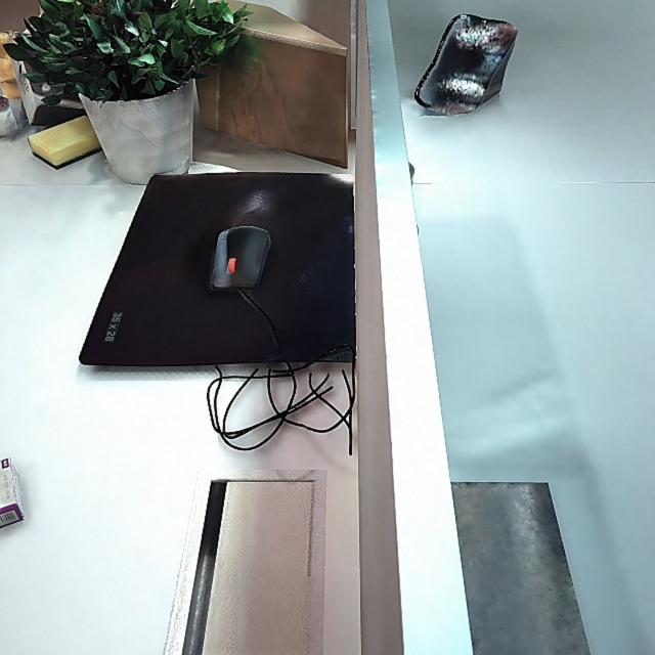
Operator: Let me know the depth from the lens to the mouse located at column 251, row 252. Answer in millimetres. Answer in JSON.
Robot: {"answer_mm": 816}
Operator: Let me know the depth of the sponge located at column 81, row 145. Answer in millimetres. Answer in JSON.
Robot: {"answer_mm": 1066}
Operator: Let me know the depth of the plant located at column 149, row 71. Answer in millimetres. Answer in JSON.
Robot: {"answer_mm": 836}
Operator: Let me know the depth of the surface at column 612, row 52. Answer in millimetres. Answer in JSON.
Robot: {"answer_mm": 1348}
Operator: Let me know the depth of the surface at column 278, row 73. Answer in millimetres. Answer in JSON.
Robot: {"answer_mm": 1002}
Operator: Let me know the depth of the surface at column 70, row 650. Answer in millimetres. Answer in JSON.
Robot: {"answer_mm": 526}
